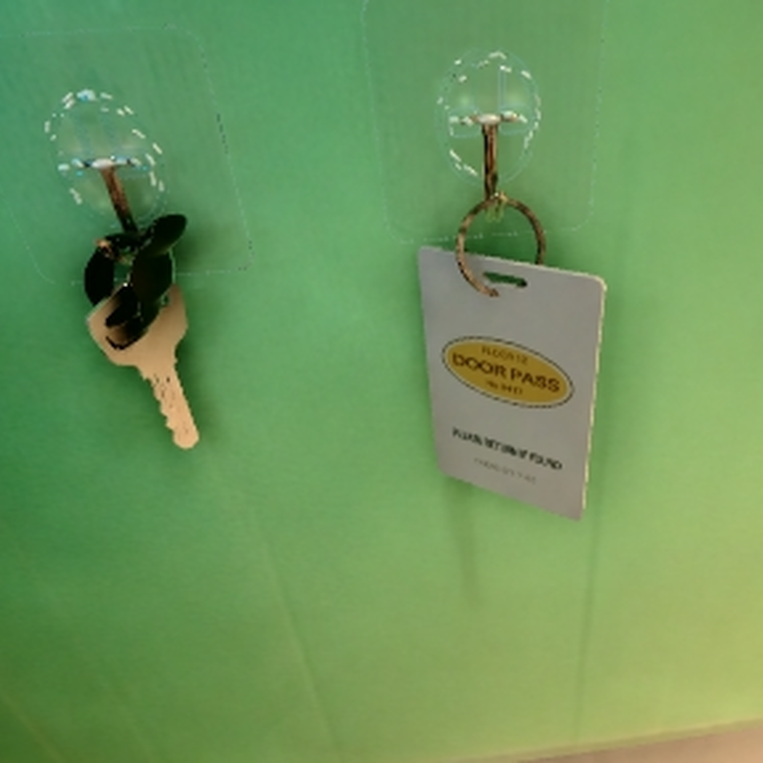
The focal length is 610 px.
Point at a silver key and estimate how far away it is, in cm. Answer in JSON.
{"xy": [149, 345], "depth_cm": 17.0}
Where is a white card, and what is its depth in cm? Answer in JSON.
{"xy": [499, 396], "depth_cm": 18.5}
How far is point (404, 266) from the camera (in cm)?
17.6
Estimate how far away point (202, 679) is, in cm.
27.5
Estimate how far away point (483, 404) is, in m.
0.190
